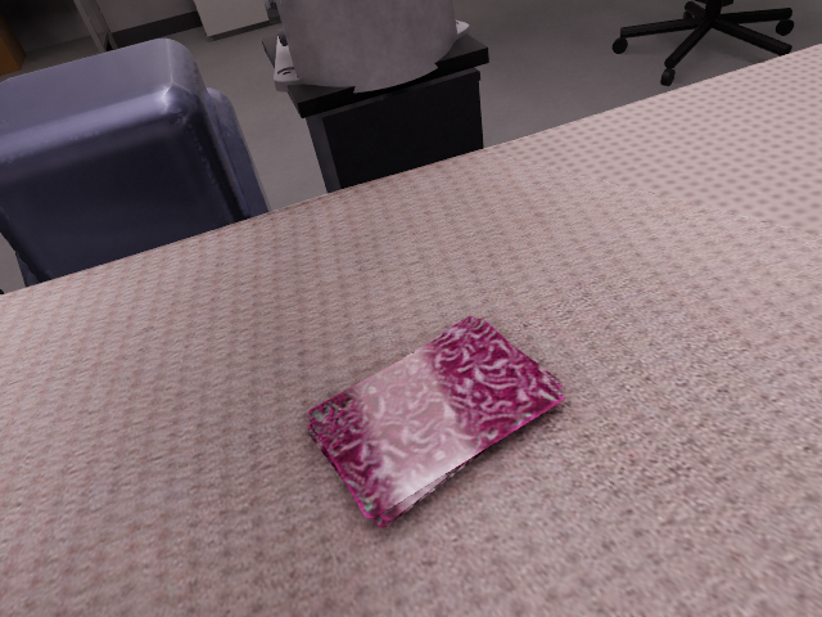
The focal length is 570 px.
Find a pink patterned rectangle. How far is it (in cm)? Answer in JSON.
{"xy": [468, 414], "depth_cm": 21.8}
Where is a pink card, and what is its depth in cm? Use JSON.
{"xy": [397, 508], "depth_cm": 19.6}
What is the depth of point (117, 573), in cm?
20.1
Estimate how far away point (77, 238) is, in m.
0.520
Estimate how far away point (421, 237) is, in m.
0.321
